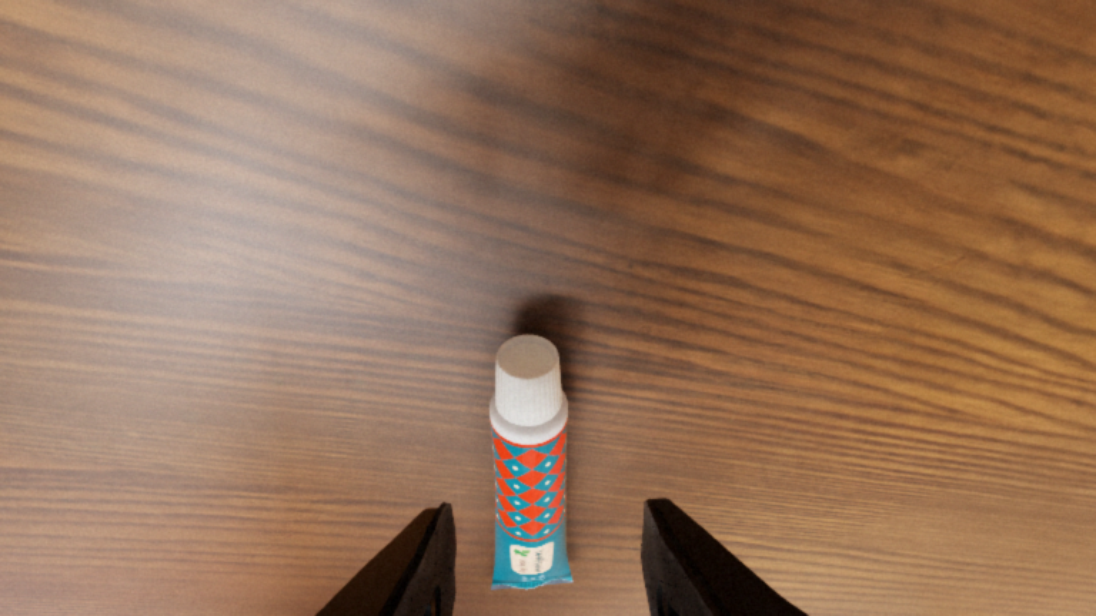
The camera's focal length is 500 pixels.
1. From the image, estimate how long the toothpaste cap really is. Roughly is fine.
2 cm
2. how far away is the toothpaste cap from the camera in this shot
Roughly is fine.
13 cm
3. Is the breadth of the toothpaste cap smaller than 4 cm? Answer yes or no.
yes
